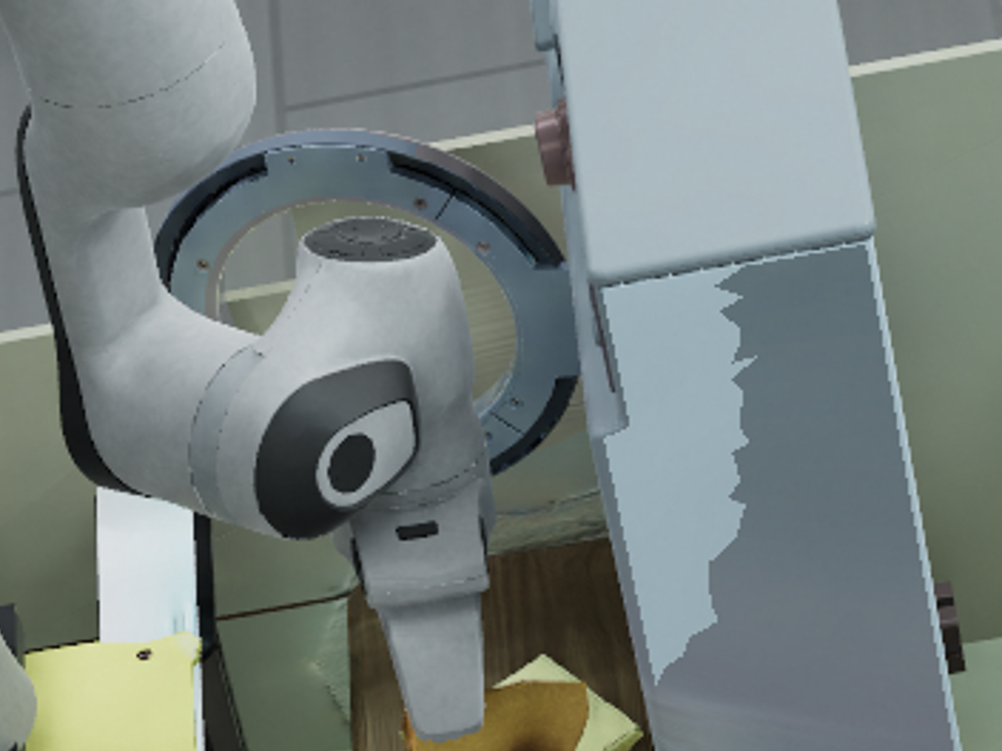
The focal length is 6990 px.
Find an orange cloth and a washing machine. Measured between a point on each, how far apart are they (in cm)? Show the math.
Orange cloth: at (530, 741), depth ≈ 374.4 cm
Washing machine: at (673, 129), depth ≈ 350.4 cm
Difference across the image ≈ 31.0 cm
Depth difference = 374.4 − 350.4 = 24.0 cm
Straight-line distance = √(difference across the image² + depth difference²) = √(31.0² + 24.0²) = 39.2 cm
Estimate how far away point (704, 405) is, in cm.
348.1
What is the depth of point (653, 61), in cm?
355.2
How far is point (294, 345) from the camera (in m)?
3.54
